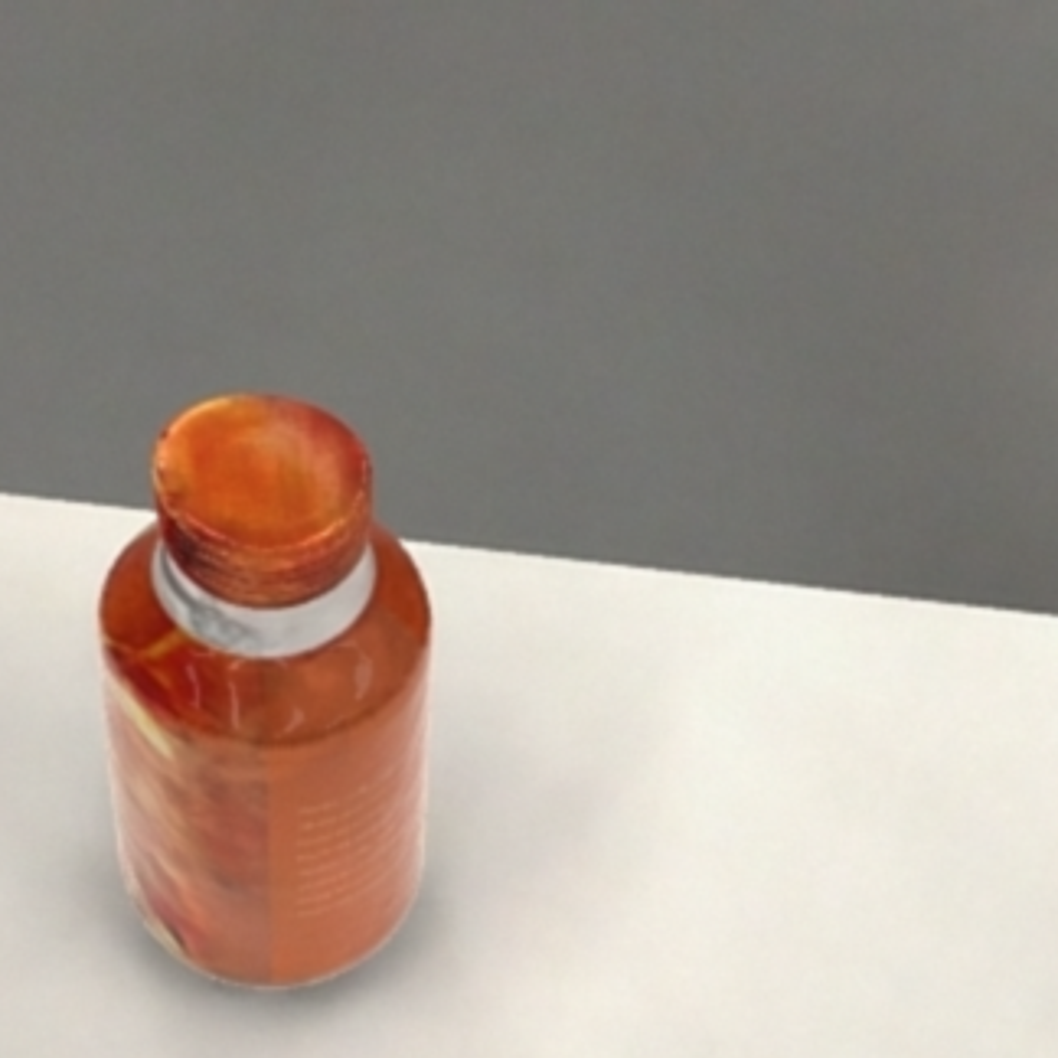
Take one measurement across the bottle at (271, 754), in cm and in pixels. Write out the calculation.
True size ≈ 6.2 cm
Opposite edges: (108, 754), (427, 754)
Size in the image = 427 - 108 = 319 px
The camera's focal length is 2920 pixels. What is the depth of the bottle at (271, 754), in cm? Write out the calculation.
Depth = focal length · true size / size in the image = 2920 · 6.2 / 319 = 56.8 cm
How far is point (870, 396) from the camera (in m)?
1.852
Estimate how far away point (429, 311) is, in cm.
186.6
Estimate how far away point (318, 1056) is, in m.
0.600
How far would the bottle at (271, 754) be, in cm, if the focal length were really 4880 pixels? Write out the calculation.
Depth = focal length · true size / size in the image = 4880 · 6.2 / 319 = 94.8 cm
